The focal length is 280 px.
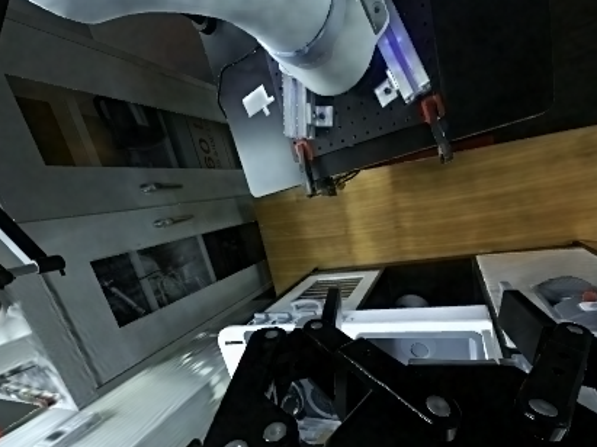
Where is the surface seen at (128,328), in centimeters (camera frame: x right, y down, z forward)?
(-46.0, 31.8, 85.3)

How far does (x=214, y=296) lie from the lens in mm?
1125

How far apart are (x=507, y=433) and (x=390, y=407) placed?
0.029 meters

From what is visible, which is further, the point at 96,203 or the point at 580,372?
the point at 96,203

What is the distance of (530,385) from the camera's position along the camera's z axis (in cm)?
5.9

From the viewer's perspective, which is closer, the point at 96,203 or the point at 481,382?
the point at 481,382

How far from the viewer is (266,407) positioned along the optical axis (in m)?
0.071

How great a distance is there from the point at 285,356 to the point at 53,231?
2.883ft

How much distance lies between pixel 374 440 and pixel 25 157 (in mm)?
968

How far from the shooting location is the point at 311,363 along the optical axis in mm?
106

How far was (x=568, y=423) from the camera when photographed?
0.158 ft

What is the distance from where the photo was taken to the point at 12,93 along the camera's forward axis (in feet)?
2.663

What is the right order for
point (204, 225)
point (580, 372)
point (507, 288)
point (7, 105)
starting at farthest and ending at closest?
1. point (204, 225)
2. point (7, 105)
3. point (507, 288)
4. point (580, 372)

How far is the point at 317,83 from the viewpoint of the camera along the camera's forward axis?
485mm

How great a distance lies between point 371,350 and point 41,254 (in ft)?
2.276

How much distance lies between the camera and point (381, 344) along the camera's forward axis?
602 millimetres

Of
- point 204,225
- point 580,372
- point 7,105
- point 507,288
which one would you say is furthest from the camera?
point 204,225

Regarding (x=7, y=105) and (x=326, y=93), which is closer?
(x=326, y=93)

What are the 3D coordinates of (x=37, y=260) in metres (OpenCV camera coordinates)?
(-0.433, 0.081, 0.571)

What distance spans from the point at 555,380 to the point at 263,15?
35.6 centimetres

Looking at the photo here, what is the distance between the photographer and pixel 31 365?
0.726 meters

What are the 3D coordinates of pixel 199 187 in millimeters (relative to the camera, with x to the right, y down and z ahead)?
(-341, -104, 1195)

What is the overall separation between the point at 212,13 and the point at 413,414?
338 mm
